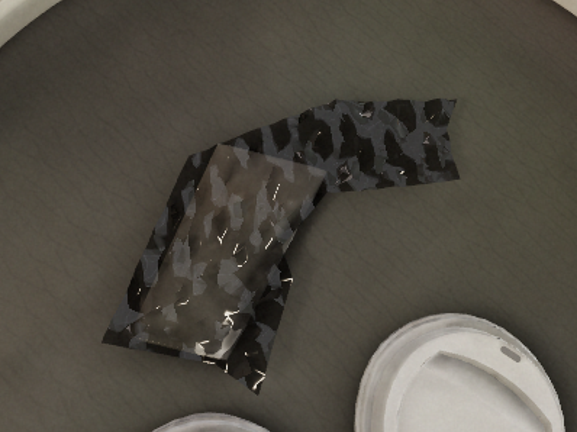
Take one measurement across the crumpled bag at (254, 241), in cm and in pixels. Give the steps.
Real size ≈ 15.3 cm
Endpoints: (151, 352), (386, 101)
Size in the image = √((386 − 151)² + (352 − 101)²) = 344 px
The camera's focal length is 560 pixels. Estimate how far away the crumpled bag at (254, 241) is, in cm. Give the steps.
Distance from the camera = focal length × real size / size in the image = 560 × 15.3 / 344 = 24.9 cm
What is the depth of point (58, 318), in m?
0.239
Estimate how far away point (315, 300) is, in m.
0.253
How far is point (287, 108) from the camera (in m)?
0.281
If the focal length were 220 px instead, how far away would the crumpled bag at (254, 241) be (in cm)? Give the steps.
Distance from the camera = focal length × real size / size in the image = 220 × 15.3 / 344 = 9.8 cm
